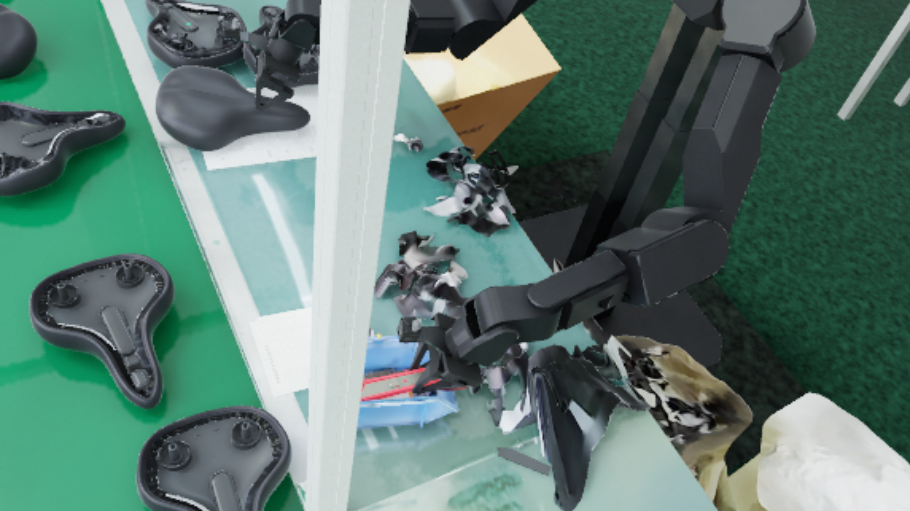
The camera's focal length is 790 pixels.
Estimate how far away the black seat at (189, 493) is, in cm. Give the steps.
Real span ≈ 15.5 cm
Edges: (137, 484), (263, 508)
Apparent span = √((263 − 137)² + (508 − 484)²) = 128 px
Distance from the camera = focal length × real span ÷ apparent span = 790 × 15.5 ÷ 128 = 95.7 cm
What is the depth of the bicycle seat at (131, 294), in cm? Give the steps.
Real span ≈ 16.9 cm
Edges: (90, 353), (156, 261)
Apparent span = √((156 − 90)² + (353 − 261)²) = 113 px
Distance from the camera = focal length × real span ÷ apparent span = 790 × 16.9 ÷ 113 = 118.2 cm
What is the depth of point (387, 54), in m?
0.486
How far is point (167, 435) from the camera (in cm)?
104.7
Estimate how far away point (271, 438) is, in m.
1.062
